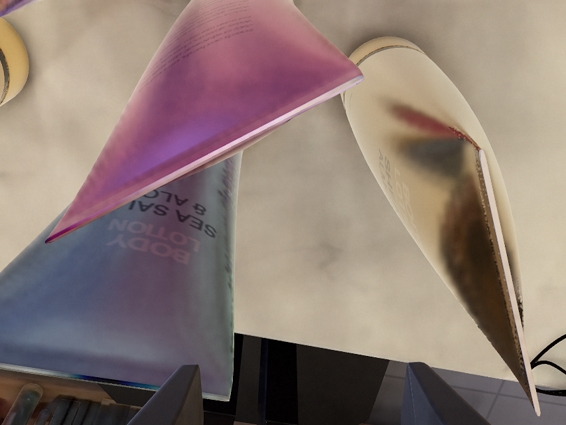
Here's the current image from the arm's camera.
Input: What is the remaining forward travel for the fingers to reach point 207,24 (cm)?
Output: About 10.1 cm, forward only.
Input: Along the approach direction, how far must the gripper still advance to reach the cream lotion tube at 399,106 (cm)?
Output: I'd say 10.3 cm.
Input: I need the approach-axis distance from the fingertips to the pink lotion tube at 182,107. Report lengths in cm.
Output: Something like 5.6 cm.
Input: find the forward offset of point 369,121 from the fingertips along the gripper's pointing direction
Report lengths in cm.
Output: Close to 13.1 cm.
